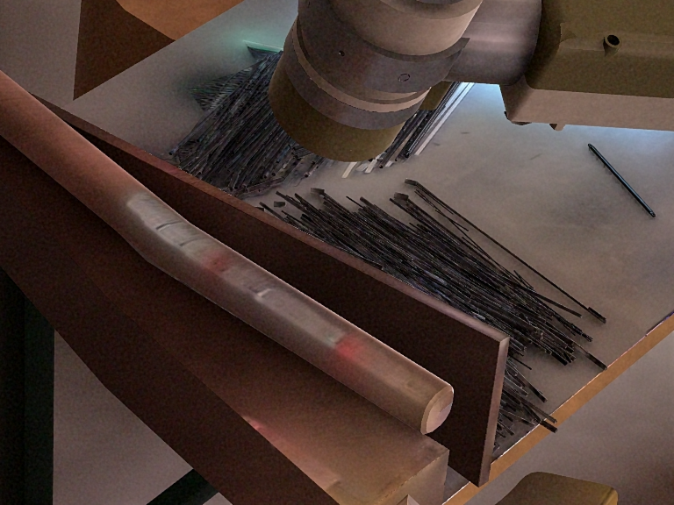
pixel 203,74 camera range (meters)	2.0
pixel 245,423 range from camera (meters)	1.6
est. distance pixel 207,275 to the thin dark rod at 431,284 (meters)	0.2
